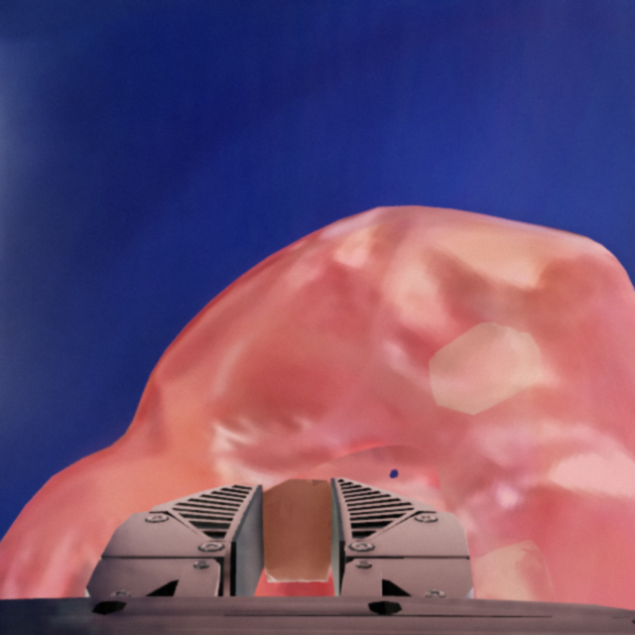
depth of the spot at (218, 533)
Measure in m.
0.124 m
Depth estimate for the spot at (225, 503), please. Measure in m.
0.149 m
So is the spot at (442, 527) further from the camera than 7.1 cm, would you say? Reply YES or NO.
YES
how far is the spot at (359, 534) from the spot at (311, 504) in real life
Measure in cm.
4.6 cm
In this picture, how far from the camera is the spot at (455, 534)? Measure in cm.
12.2 cm
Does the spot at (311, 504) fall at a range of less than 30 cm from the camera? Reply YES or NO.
YES
